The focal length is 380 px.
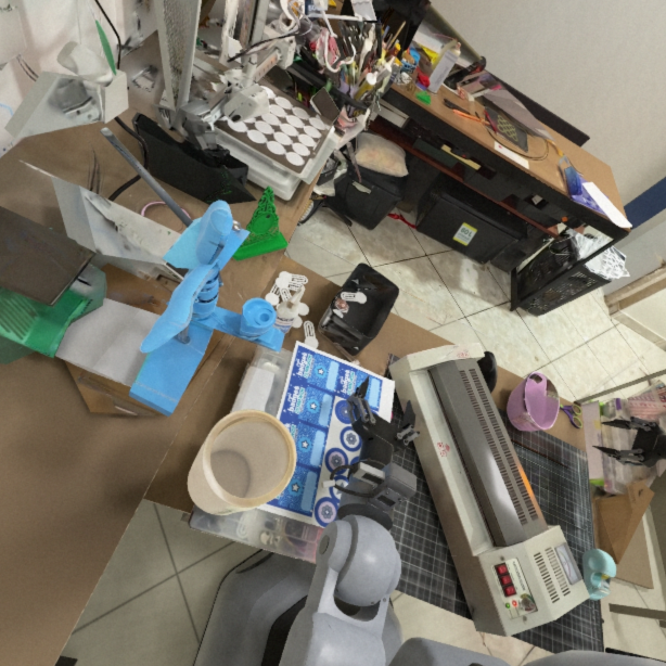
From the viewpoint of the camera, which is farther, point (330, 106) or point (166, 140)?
point (330, 106)

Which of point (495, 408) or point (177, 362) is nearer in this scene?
point (177, 362)

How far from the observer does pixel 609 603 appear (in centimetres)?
166.0

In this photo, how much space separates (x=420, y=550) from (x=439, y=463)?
0.160 metres

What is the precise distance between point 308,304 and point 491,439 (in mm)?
472

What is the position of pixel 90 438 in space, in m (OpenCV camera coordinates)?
(-0.365, 0.160, 0.572)

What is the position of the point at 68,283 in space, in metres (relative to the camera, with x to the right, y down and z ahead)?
(-0.394, -0.073, 0.567)

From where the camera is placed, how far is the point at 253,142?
936 mm

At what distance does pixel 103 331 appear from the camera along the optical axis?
58.1 centimetres

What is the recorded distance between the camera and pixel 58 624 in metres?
0.472

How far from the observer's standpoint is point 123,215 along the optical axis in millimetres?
669

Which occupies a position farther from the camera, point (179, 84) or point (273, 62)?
point (273, 62)

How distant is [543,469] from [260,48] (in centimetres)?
108.6

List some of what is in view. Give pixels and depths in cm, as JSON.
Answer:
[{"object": "cream-white cylinder", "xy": [250, 456], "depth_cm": 57.0}, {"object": "lilac plastic tub", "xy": [533, 404], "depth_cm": 97.4}, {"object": "green ornate stand", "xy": [263, 238], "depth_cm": 82.6}, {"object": "bright blue model", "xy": [137, 340], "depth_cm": 57.9}]

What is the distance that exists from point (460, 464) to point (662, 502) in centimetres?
193.5

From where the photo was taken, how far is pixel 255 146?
93.4cm

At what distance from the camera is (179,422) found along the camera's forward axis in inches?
24.79

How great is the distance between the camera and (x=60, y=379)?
59.2 cm
